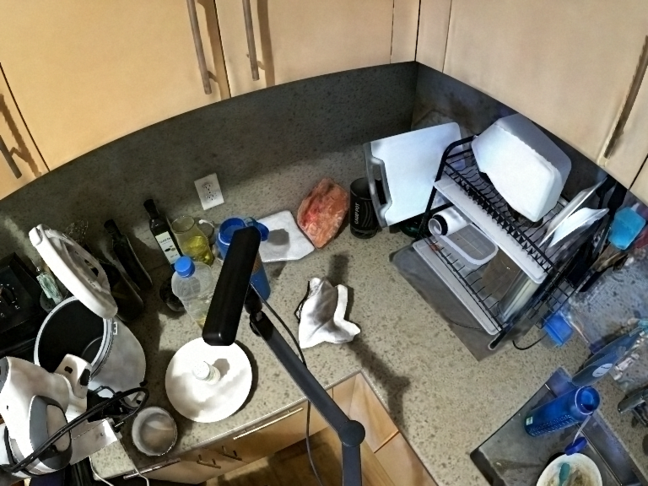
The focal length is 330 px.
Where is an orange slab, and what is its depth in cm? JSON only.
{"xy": [325, 217], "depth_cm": 105.4}
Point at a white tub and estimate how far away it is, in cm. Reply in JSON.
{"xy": [532, 164], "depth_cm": 59.4}
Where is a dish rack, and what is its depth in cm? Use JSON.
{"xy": [488, 210], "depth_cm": 71.2}
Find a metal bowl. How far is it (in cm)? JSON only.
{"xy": [153, 434], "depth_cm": 65.4}
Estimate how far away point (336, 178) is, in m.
1.174
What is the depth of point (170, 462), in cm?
67.5
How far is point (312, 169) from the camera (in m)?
1.090
